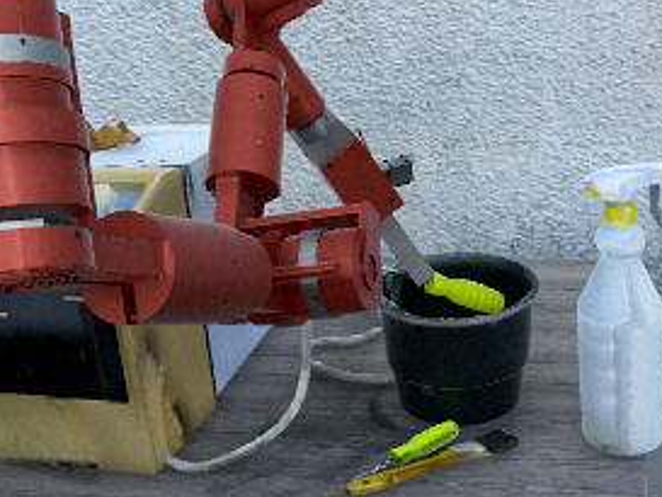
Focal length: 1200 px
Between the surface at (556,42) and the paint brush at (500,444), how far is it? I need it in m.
1.01 m

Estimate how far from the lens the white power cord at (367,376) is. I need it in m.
1.29 m

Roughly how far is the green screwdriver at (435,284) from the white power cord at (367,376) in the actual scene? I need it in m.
0.18 m

